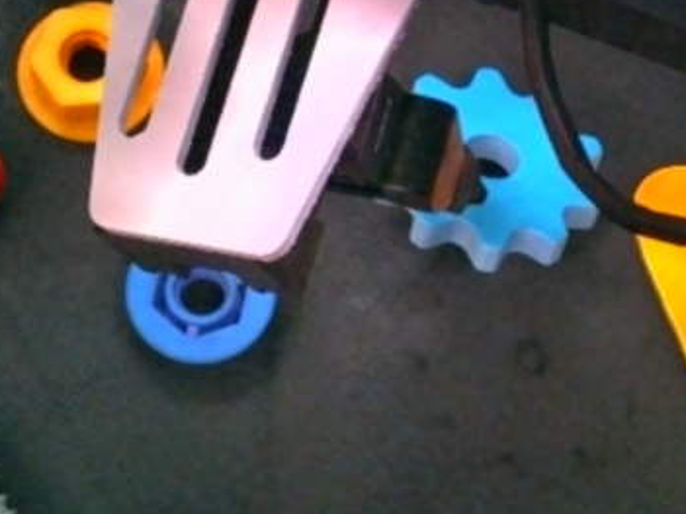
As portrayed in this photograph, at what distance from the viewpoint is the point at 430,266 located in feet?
3.389

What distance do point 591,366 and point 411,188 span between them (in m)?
0.174

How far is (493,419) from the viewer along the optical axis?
1.022 metres

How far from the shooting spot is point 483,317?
1.029 m

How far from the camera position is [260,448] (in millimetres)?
1022

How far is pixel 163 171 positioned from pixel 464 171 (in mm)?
102

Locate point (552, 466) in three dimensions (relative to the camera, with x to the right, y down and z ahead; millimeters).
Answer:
(48, 48, 1019)

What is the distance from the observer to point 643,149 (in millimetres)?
1039

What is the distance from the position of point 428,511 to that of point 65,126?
124mm

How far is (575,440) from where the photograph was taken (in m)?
1.020

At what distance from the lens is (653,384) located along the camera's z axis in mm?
1023

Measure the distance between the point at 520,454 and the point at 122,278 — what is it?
101 millimetres

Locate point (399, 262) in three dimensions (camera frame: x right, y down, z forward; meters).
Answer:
(0.013, 0.001, 1.033)

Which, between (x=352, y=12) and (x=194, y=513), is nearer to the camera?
(x=352, y=12)

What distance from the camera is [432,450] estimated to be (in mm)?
1021

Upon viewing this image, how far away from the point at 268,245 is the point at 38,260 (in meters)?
0.225

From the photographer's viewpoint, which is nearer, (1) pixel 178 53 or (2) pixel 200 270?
(1) pixel 178 53

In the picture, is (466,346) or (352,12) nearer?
(352,12)

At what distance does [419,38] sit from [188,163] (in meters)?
0.208

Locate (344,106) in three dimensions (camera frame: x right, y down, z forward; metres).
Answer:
(0.000, -0.028, 0.822)

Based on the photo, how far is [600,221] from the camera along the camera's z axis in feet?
3.395
